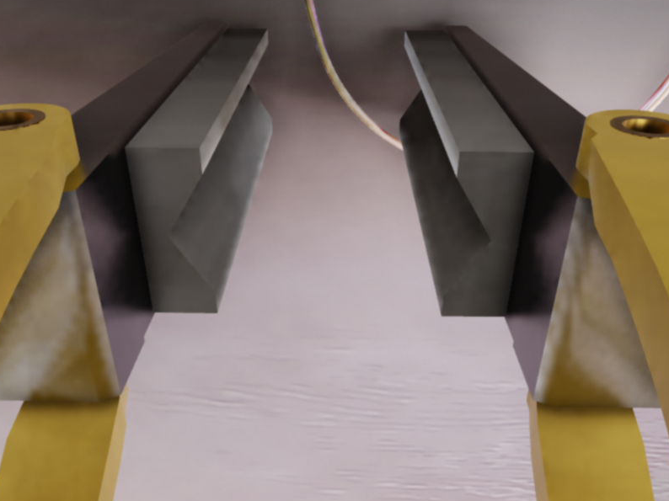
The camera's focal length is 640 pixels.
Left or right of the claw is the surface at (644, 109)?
right
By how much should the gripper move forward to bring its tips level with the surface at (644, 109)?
0.9 centimeters
